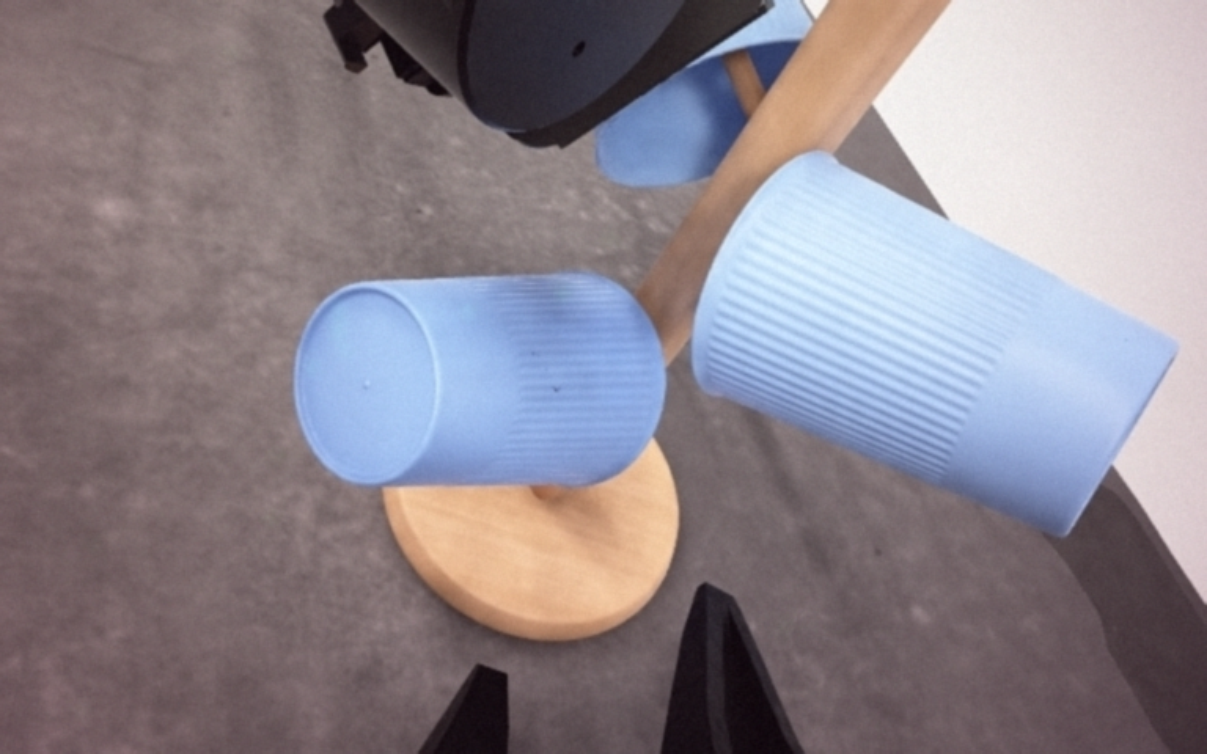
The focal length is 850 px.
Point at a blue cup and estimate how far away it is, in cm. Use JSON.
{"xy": [370, 413], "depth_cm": 24.4}
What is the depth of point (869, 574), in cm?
50.1
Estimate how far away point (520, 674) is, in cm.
37.7
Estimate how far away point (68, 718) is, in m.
0.300
